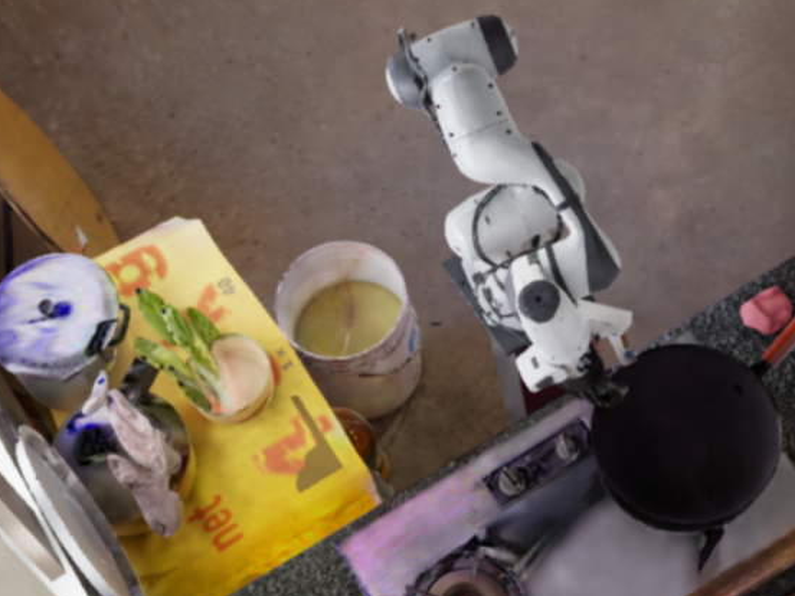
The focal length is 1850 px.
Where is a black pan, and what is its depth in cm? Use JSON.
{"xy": [681, 415], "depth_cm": 317.0}
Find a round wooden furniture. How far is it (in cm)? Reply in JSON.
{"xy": [36, 192], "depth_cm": 423.6}
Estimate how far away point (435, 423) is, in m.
4.260
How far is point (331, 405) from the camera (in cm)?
426.8
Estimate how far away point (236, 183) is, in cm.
466.0
